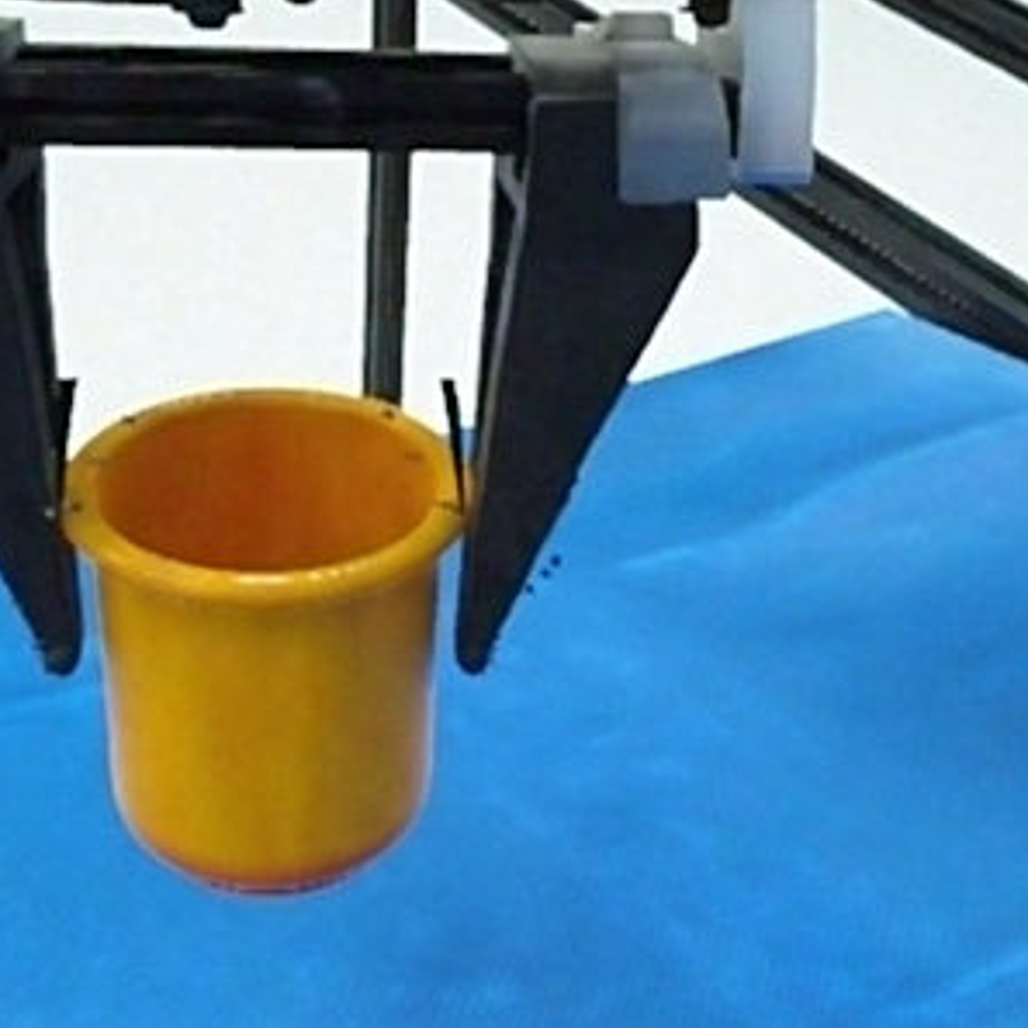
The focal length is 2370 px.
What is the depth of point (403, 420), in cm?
36.5
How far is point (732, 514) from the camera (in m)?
0.566
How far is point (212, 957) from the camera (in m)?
0.418
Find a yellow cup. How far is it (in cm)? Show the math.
Pixel: (233, 496)
Edge pixels: (206, 885), (286, 384)
Size in pixels = √((286 - 206)² + (885 - 384)²) = 507 px
Physical size ≈ 7.8 cm
Depth = focal length × physical size / size in pixels = 2370 × 7.8 / 507 = 36.5 cm
